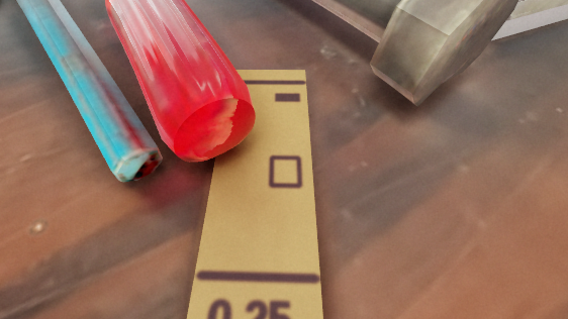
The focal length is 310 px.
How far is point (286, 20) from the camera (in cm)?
14.6
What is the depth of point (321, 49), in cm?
13.5
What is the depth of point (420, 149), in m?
0.107
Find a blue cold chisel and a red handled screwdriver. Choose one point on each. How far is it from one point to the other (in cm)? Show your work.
Blue cold chisel: pixel (107, 127), depth ~ 9.0 cm
Red handled screwdriver: pixel (180, 58), depth ~ 8.5 cm
Gap across the image ~ 2.9 cm
Depth gap = 9.0 - 8.5 = 0.5 cm
Total distance = sqrt(gap across the image**2 + depth gap**2) = sqrt(2.9**2 + 0.5**2) = 2.9 cm
